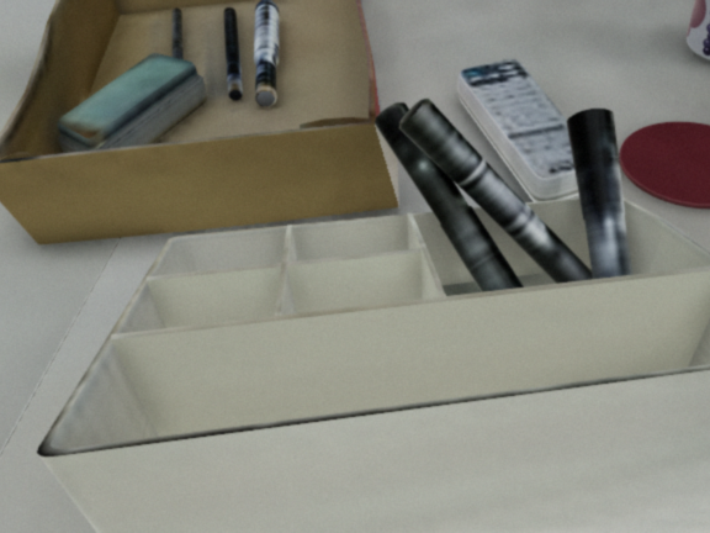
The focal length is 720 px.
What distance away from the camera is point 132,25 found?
0.660m

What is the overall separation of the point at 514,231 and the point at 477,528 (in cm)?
14.6

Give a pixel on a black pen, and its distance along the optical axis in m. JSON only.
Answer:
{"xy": [232, 28], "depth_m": 0.614}

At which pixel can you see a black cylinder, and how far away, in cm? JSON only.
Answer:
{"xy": [435, 136], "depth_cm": 31.8}

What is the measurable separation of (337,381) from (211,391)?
48 millimetres

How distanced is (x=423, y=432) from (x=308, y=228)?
0.172m

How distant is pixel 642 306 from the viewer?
261 mm

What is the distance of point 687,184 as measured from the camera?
434mm

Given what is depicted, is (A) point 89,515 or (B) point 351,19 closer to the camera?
(A) point 89,515

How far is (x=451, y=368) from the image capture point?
278 millimetres

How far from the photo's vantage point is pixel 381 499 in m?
0.223

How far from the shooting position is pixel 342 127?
15.25 inches

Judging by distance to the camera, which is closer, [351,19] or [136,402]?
[136,402]

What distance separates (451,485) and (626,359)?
10.6cm

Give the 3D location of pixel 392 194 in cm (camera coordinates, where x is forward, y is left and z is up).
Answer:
(43.6, -2.3, 4.4)

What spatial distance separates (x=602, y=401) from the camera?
0.647ft

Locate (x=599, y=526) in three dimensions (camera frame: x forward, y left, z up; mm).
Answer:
(252, -87, -93)

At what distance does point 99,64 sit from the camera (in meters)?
0.606

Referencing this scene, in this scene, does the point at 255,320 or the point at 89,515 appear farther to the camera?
the point at 255,320

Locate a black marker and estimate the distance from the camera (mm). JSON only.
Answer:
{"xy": [603, 217], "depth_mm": 329}
